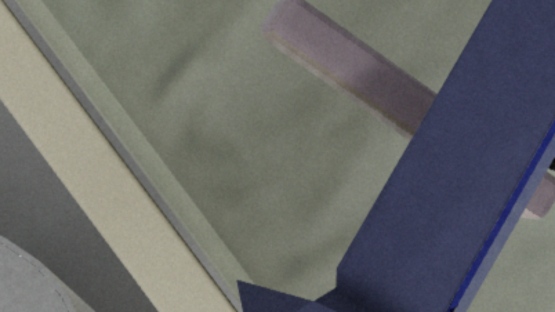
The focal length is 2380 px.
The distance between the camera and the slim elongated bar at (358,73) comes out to 61.2 cm.
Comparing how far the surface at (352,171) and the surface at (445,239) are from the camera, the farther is the surface at (352,171).
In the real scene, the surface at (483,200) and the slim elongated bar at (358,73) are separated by 10.9 cm, point to point.
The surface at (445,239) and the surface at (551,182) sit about 12.1 cm from each other.
